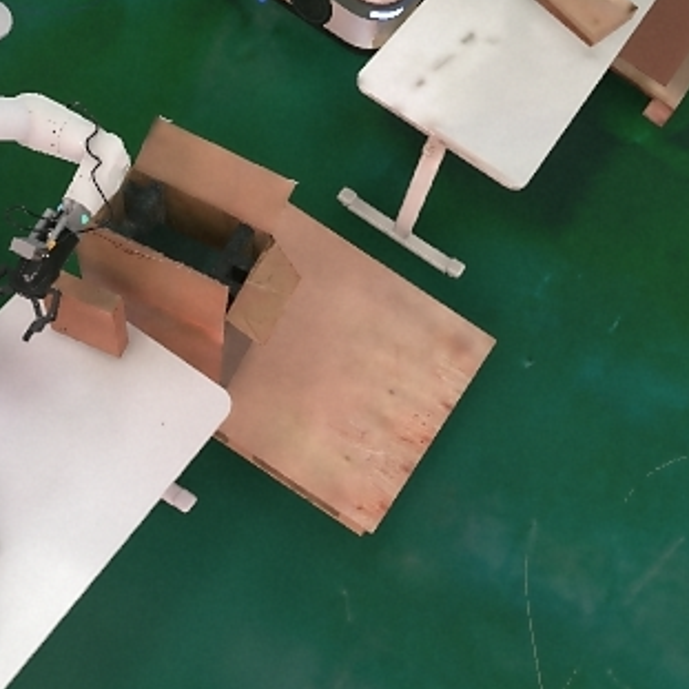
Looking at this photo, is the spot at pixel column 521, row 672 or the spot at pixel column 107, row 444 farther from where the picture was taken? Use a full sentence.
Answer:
Between the spot at pixel column 521, row 672 and the spot at pixel column 107, row 444, the object deeper in the scene is the spot at pixel column 521, row 672.
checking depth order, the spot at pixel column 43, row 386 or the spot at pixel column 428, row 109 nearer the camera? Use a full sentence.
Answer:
Between the spot at pixel column 428, row 109 and the spot at pixel column 43, row 386, the nearer to the camera turns out to be the spot at pixel column 43, row 386.
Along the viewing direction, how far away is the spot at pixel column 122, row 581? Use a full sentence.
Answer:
The photo places the spot at pixel column 122, row 581 at a depth of 2.65 m.
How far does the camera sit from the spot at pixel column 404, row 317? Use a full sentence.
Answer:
The range from the camera to the spot at pixel column 404, row 317 is 2.98 m.
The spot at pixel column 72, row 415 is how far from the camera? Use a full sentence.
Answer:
The depth of the spot at pixel column 72, row 415 is 2.13 m.
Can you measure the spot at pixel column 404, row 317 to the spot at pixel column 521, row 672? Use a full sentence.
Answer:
A string stretched from the spot at pixel column 404, row 317 to the spot at pixel column 521, row 672 would measure 1.20 m.
